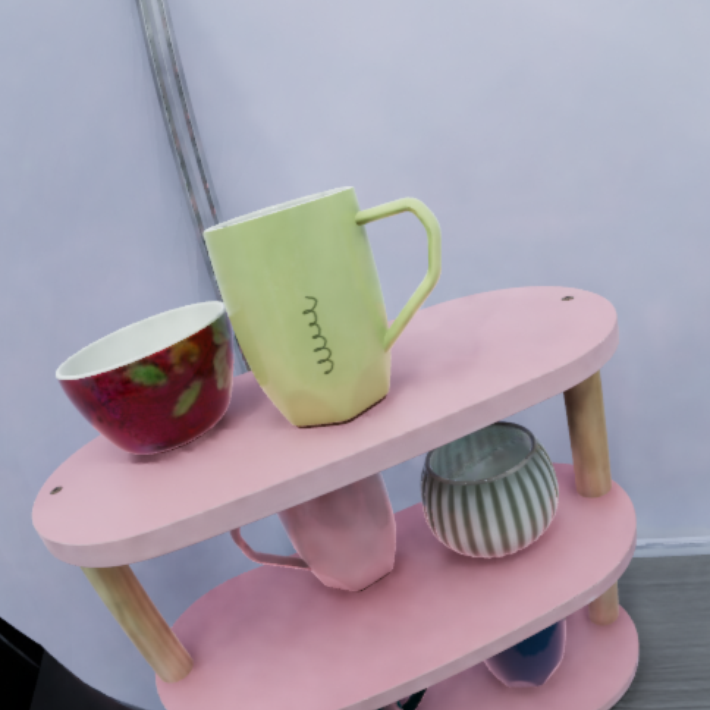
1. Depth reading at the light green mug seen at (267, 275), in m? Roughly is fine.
0.26 metres.
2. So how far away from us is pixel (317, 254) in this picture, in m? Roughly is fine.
0.26 metres.
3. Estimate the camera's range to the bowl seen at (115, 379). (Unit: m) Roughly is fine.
0.28 metres.
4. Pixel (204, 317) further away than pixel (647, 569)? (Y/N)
N.
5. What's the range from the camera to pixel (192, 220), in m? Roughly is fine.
0.67 metres.
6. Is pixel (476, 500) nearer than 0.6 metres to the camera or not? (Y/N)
Y.
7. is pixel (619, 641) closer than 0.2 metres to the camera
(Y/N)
N.
